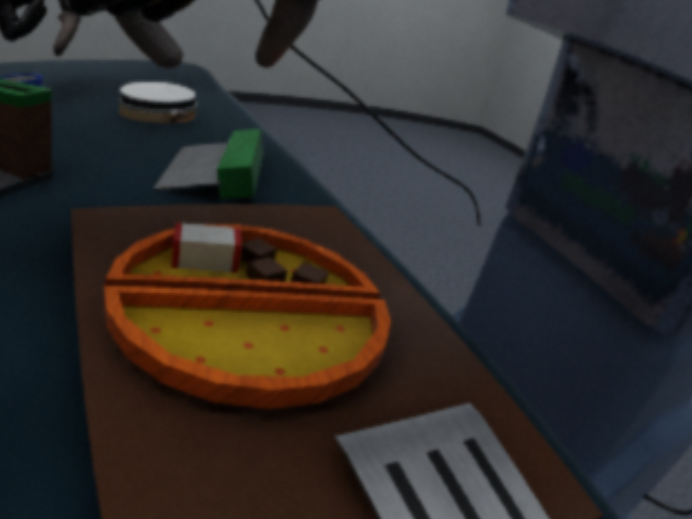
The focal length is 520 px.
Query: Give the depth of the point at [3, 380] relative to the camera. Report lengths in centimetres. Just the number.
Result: 15.4
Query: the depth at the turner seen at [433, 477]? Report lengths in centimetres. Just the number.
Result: 14.4
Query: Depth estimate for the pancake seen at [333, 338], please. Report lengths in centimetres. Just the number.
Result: 19.1
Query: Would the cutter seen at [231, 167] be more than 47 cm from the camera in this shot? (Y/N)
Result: N
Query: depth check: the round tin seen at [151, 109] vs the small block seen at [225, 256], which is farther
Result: round tin
